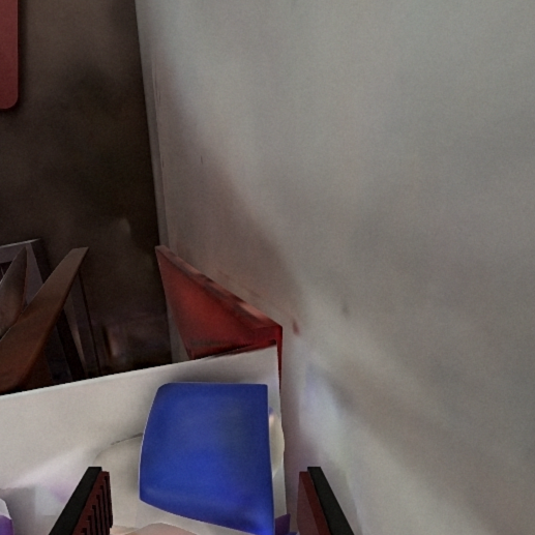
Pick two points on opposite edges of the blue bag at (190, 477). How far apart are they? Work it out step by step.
Physical size ≈ 5.2 cm
Edge pixels: (138, 476), (271, 479)
Size in pixels = sqrt((271 - 138)^2 + (479 - 476)^2) = 133 px
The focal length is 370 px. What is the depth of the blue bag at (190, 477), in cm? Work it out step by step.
Depth = focal length * physical size / size in pixels = 370 * 5.2 / 133 = 14.5 cm
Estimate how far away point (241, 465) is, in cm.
14.3
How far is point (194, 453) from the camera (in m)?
0.146
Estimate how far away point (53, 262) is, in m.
0.861
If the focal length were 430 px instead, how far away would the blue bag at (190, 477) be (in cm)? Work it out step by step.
Depth = focal length * physical size / size in pixels = 430 * 5.2 / 133 = 16.8 cm
